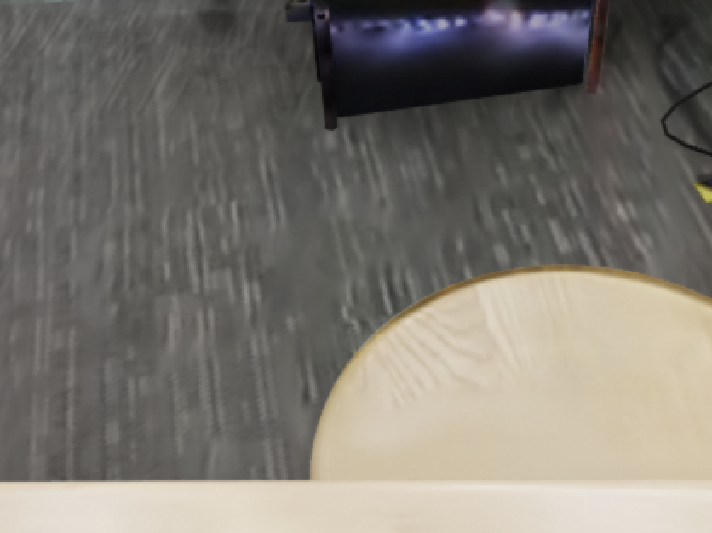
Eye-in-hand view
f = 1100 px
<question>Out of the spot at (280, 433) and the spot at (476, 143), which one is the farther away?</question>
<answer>spot at (476, 143)</answer>
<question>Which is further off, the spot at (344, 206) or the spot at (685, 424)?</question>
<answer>spot at (344, 206)</answer>
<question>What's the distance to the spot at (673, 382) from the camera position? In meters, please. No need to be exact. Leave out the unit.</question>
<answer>0.7</answer>
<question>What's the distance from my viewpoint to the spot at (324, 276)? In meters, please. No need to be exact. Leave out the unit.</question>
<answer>1.7</answer>
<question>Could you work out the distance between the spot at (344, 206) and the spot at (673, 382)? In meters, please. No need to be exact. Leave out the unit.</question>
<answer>1.2</answer>
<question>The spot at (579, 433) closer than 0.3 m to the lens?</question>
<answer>nope</answer>
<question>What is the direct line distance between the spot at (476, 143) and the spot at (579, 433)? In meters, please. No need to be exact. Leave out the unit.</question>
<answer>1.3</answer>
